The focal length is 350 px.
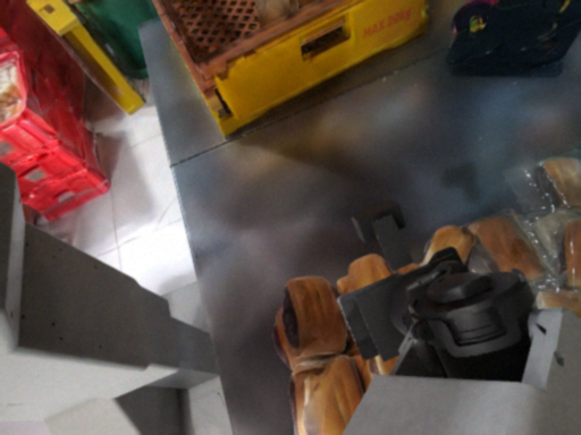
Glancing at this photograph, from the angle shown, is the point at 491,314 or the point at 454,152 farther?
the point at 454,152

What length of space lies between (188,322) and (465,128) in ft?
3.055

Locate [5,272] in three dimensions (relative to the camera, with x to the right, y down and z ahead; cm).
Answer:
(-27.4, 5.3, 33.4)

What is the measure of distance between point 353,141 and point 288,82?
0.193 metres

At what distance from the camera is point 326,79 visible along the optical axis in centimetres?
81.8

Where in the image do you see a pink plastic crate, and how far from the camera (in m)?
(207, 84), 0.696 m

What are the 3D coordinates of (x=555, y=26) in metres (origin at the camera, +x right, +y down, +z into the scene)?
(0.505, -0.365, 0.662)

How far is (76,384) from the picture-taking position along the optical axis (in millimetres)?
538

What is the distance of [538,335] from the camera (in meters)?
0.165

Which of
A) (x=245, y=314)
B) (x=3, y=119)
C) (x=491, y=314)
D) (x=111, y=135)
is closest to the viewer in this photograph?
(x=491, y=314)

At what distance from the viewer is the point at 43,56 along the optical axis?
1.873m

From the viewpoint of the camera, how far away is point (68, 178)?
5.467 ft

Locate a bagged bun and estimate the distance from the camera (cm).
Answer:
(557, 258), 51.7 cm

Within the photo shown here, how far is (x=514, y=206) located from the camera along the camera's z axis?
0.604m

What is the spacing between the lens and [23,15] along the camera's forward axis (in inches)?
71.16

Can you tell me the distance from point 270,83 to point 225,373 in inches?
22.54

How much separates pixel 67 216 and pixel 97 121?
2.112 feet

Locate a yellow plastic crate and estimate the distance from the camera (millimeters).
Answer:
(270,68), 712 millimeters

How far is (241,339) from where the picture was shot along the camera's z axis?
590mm

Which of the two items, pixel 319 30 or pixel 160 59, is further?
pixel 160 59

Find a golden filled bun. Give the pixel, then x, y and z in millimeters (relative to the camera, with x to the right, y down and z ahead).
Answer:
(303, 321), at (18, 145, 485)
